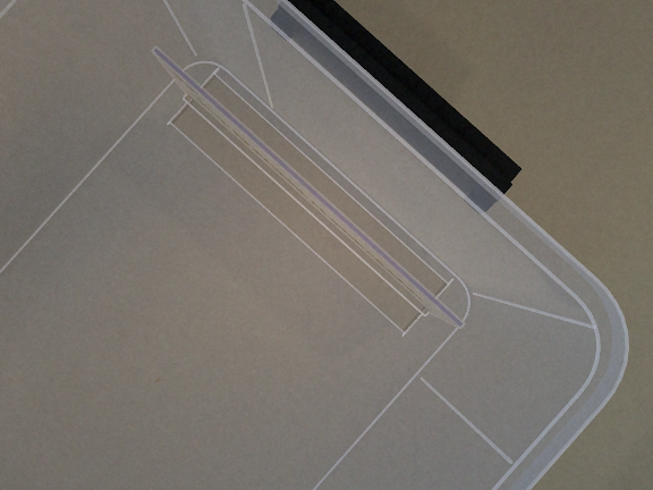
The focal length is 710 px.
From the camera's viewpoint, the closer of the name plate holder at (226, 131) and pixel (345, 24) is pixel (345, 24).
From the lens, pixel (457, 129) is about 32 cm away.
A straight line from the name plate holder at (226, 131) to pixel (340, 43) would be 15 cm long.
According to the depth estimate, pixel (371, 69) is 31 cm from the camera.
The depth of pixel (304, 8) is 31 cm.
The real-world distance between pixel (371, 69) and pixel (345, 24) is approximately 3 cm.
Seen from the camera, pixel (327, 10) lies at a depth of 32 cm.
